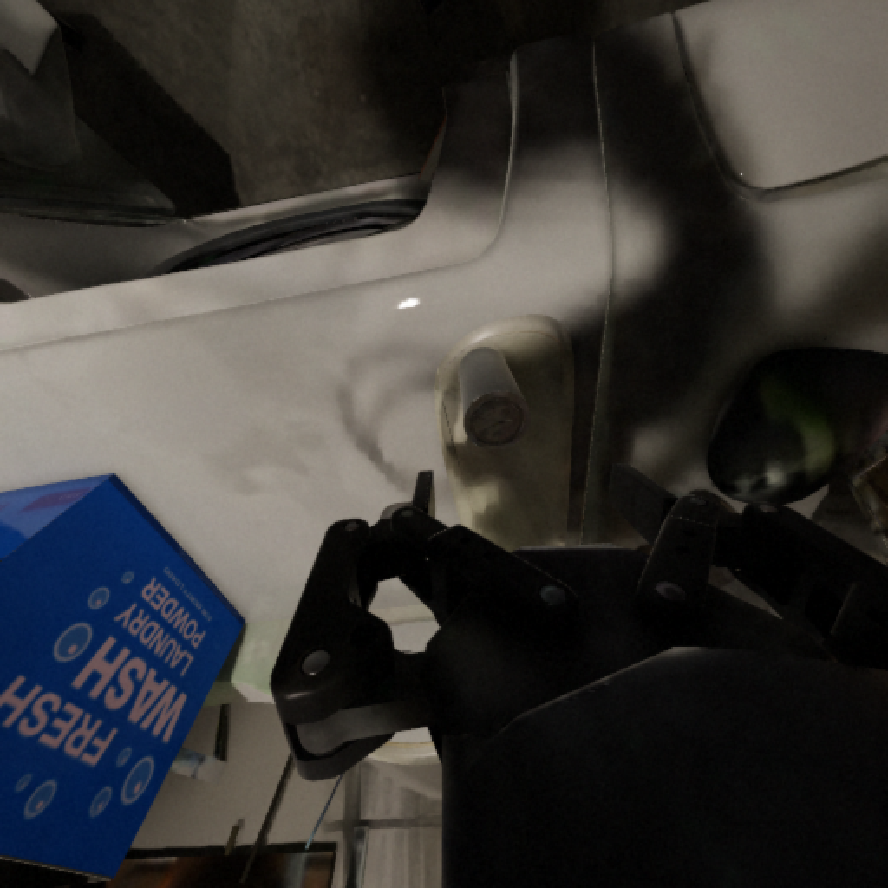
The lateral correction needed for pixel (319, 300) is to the left.
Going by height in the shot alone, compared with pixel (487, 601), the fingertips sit higher.
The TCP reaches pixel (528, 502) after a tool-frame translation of 0.054 metres right, 0.108 metres down and 0.161 metres forward.
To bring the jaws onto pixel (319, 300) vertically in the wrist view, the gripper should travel 0.094 metres up.
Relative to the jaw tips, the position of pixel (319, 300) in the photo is higher.
